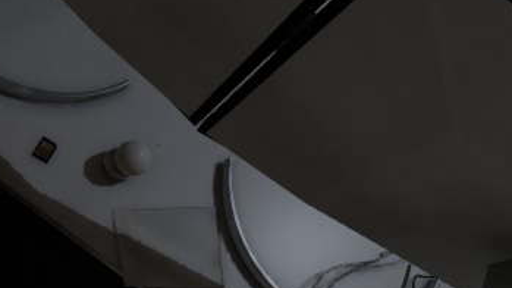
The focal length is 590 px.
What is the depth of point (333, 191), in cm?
60.9
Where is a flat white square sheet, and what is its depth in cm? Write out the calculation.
Location: (178, 263)
Edge pixels: (167, 208), (170, 287)
Apparent size = sqrt((170 - 167)^2 + (287 - 208)^2) = 79 px
Physical size: about 11.1 cm
Depth = focal length * physical size / apparent size = 590 * 11.1 / 79 = 82.9 cm
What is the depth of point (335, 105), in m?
0.514
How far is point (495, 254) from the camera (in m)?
0.593
